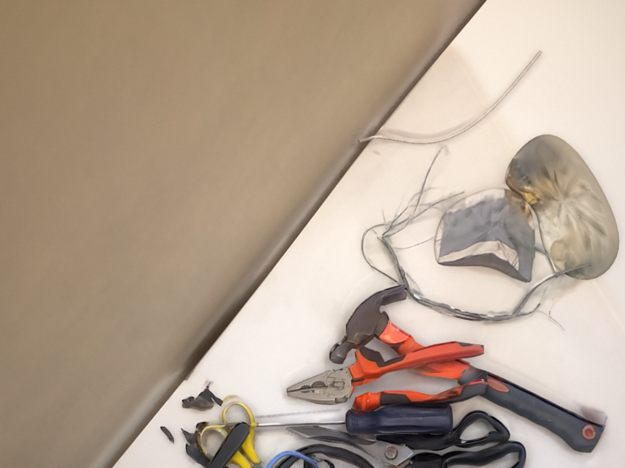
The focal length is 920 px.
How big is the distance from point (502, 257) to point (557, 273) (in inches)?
2.40

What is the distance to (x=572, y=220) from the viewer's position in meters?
1.02

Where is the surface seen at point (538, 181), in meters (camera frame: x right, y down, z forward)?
(0.257, -0.059, 1.046)

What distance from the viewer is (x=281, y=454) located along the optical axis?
0.91 m

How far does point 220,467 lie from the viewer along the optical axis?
925 millimetres

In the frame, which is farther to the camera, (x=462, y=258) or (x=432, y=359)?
(x=462, y=258)

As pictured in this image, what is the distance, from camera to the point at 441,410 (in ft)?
3.01

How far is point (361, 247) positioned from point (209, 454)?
0.28 meters

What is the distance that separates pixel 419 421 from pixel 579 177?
1.133ft

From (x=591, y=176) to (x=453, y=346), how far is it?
0.27 m

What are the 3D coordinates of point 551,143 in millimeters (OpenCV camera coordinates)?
(278, -106, 1072)

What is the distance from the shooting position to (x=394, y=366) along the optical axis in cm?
94.5

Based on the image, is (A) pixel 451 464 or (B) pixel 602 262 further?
(B) pixel 602 262

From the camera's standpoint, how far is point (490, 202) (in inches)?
40.77

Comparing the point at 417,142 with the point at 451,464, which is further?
the point at 417,142

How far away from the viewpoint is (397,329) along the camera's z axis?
38.28 inches

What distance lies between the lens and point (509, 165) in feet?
3.50

